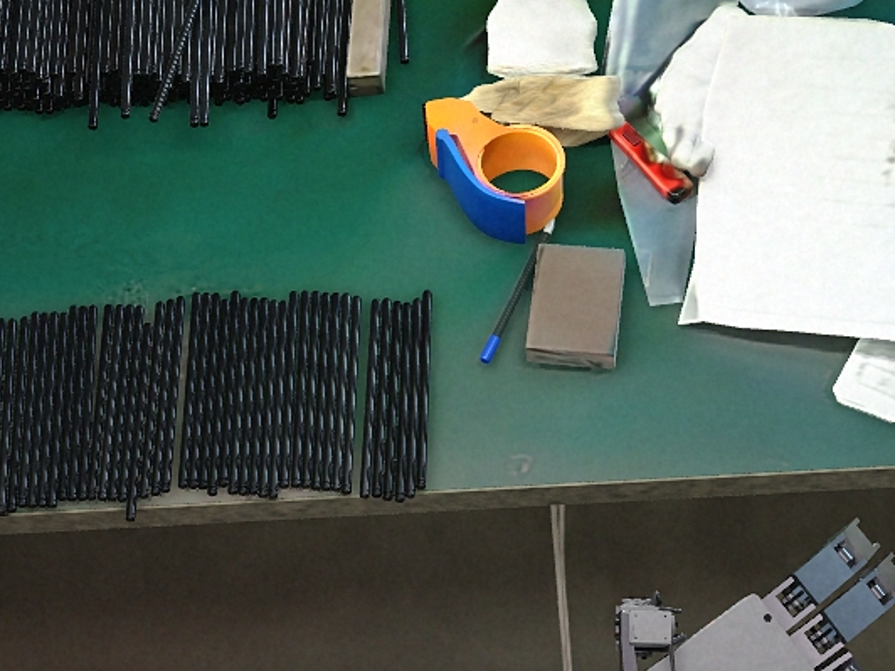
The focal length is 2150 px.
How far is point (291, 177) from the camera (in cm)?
180.8
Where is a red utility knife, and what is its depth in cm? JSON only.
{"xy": [633, 148], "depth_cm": 176.1}
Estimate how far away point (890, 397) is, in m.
1.639
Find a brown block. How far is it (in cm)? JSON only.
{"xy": [577, 338], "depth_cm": 167.1}
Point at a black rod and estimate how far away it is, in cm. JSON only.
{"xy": [130, 24], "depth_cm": 182.3}
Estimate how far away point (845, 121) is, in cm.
174.3
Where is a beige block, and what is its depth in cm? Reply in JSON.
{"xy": [372, 51], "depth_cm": 182.1}
